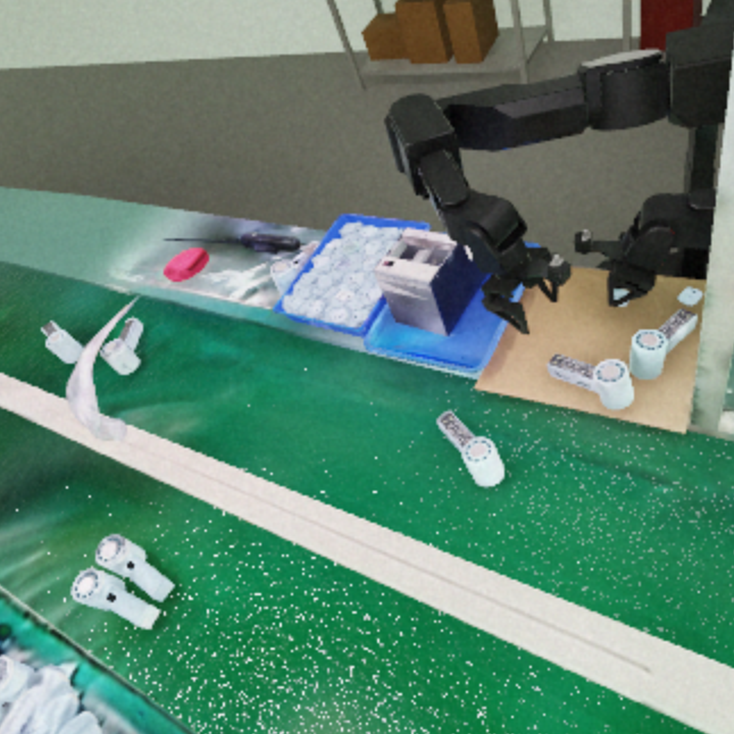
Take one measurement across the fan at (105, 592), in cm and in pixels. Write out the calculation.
True size ≈ 15.0 cm
Opposite edges: (75, 580), (158, 614)
Size in pixels = √((158 − 75)² + (614 − 580)²) = 90 px
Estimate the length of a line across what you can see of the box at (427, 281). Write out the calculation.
True size ≈ 18.4 cm
Opposite edges: (385, 254), (467, 306)
Size in pixels = √((467 − 385)² + (306 − 254)²) = 97 px
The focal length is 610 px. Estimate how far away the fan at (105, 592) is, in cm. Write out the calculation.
Distance = focal length × true size / size in pixels = 610 × 15.0 / 90 = 101.7 cm
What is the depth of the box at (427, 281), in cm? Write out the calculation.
Distance = focal length × true size / size in pixels = 610 × 18.4 / 97 = 115.7 cm
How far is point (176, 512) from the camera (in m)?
1.10
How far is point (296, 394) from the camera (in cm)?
120.2
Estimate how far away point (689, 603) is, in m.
0.80
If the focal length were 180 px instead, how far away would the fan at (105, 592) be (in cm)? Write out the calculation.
Distance = focal length × true size / size in pixels = 180 × 15.0 / 90 = 30.0 cm
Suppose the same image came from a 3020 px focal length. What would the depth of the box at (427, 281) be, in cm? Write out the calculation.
Distance = focal length × true size / size in pixels = 3020 × 18.4 / 97 = 572.9 cm
